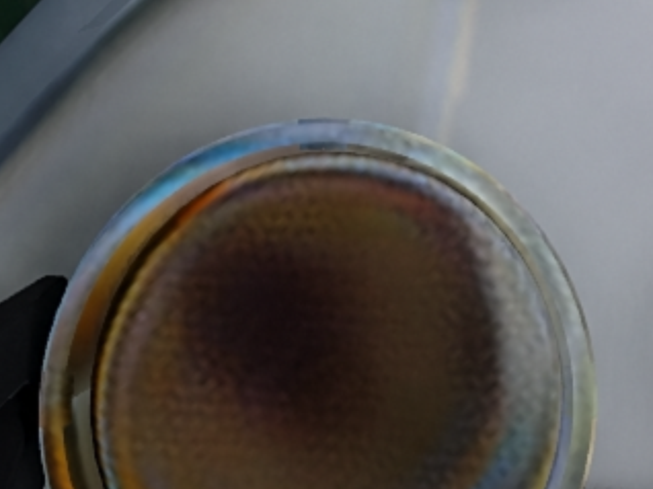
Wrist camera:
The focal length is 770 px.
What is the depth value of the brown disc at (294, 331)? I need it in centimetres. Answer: 10.3 centimetres
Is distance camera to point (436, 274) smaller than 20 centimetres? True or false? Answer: true
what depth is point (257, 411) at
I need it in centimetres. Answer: 10.3 centimetres
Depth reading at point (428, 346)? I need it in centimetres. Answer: 10.1 centimetres
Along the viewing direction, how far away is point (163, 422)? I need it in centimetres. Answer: 10.3 centimetres
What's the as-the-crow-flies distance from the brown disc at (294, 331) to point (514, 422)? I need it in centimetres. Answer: 3.0 centimetres
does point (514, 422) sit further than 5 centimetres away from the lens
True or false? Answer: true
